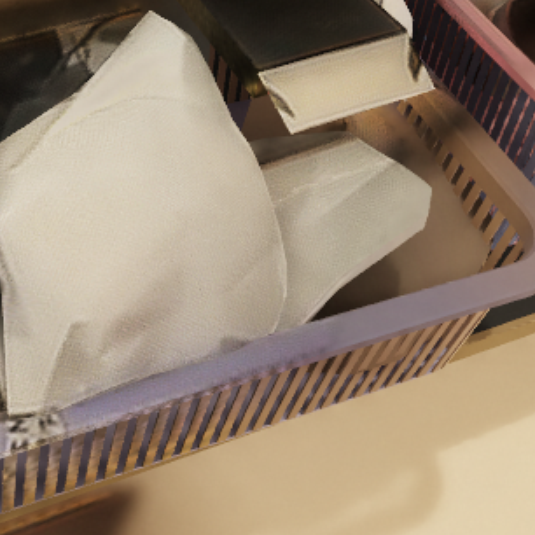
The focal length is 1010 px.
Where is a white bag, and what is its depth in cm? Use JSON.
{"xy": [132, 277], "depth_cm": 42.6}
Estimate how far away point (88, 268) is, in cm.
42.3
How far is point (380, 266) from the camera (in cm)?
55.6
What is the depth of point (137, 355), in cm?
43.2
